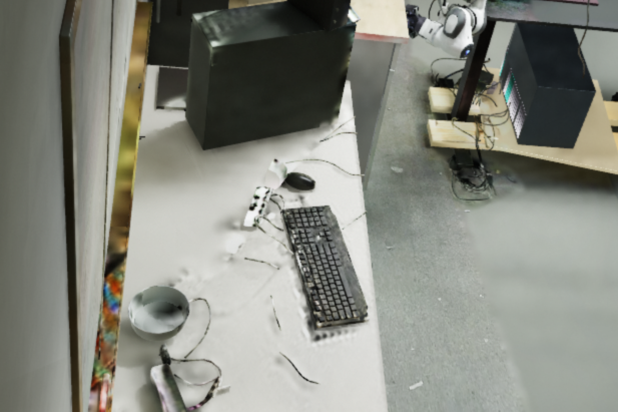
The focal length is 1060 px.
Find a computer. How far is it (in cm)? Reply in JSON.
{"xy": [302, 75], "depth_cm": 340.8}
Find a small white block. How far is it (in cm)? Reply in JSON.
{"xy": [275, 176], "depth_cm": 324.0}
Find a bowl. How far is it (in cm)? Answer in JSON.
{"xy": [151, 316], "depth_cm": 291.6}
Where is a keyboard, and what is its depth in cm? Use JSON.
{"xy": [322, 242], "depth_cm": 322.6}
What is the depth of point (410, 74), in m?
5.110
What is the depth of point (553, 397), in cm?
383.9
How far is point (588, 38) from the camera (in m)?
5.625
